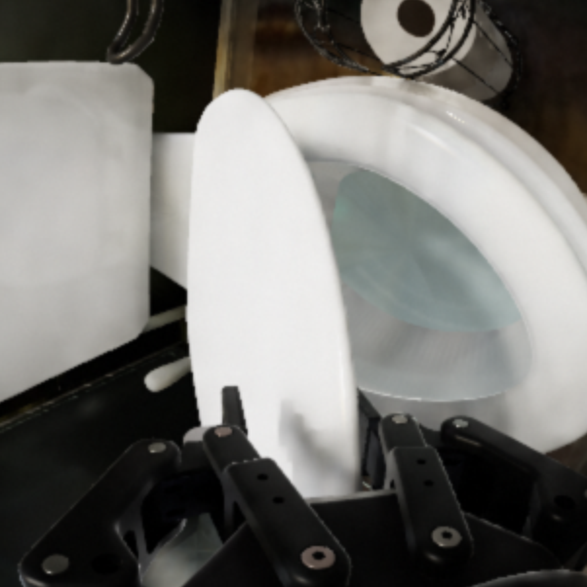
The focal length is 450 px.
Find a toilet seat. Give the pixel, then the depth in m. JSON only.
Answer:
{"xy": [548, 391], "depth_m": 0.319}

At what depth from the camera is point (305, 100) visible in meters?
0.384

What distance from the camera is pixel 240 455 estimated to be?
107 mm

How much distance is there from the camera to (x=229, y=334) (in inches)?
10.80

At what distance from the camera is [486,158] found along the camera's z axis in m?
0.310

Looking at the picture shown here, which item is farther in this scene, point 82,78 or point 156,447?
point 82,78

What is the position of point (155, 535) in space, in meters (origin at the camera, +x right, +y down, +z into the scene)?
(-0.036, 0.065, 0.104)

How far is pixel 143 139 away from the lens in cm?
52.5

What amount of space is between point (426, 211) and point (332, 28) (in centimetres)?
45.8

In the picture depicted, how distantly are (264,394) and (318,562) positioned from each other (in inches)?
5.51

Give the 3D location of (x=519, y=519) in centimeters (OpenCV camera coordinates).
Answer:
(6.8, 6.1, 10.8)

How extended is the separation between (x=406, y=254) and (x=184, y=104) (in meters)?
0.526

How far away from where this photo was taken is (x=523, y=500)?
0.112 metres

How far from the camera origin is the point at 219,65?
2.685 ft

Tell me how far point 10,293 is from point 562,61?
2.671 feet

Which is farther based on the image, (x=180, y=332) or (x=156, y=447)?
(x=180, y=332)

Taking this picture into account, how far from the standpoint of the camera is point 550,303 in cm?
30.3

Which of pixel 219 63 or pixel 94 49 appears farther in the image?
pixel 219 63
